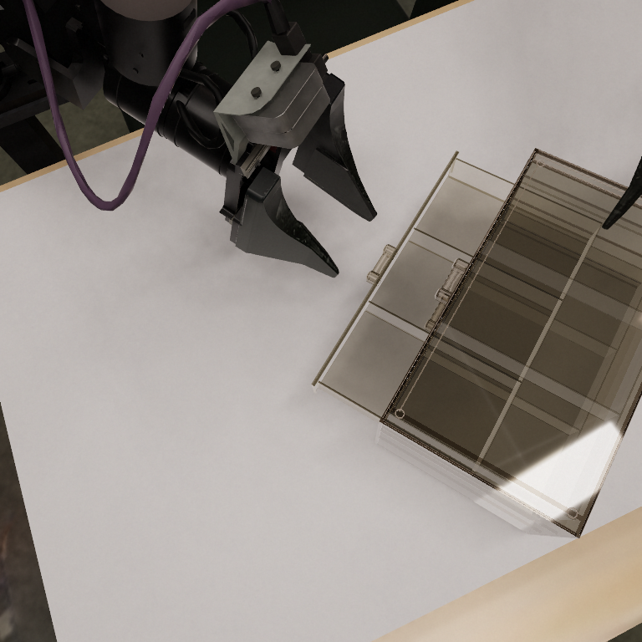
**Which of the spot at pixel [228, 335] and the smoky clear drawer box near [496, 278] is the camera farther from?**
spot at pixel [228, 335]

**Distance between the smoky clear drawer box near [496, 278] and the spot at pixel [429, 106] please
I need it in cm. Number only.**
26.0

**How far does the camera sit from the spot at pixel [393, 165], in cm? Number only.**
53.7

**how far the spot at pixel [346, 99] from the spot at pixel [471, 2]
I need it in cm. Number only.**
18.5

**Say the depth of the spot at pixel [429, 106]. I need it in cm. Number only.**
55.8

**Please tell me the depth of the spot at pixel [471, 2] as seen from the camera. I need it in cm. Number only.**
60.1

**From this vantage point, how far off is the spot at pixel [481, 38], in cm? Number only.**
58.3

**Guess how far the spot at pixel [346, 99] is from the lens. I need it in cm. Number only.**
56.8

